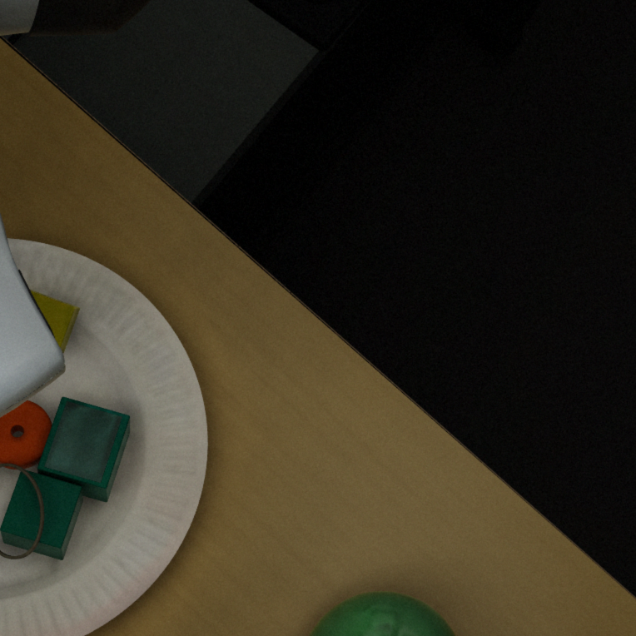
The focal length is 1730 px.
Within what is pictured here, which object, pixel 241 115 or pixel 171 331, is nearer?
pixel 171 331

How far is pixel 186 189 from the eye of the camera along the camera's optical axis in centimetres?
108.4

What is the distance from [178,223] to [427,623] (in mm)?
273

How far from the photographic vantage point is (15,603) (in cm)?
85.4

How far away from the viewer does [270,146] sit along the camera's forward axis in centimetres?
187.7

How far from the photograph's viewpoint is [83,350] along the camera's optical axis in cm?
91.8

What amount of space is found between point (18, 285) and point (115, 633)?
0.27 m

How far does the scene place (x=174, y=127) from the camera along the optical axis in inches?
43.27

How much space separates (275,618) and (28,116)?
314 millimetres

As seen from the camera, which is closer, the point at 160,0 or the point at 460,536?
the point at 460,536

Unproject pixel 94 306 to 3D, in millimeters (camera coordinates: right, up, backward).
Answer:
(-118, 6, -916)

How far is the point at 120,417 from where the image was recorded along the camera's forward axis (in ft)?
2.88

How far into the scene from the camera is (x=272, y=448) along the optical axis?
0.91m

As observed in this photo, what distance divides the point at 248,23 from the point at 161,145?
10.6 cm

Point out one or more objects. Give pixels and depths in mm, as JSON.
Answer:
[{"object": "large teal block", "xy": [89, 449], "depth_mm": 870}]

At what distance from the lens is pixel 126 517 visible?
2.886 ft

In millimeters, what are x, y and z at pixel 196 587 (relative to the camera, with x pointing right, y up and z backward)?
(-62, -137, -880)
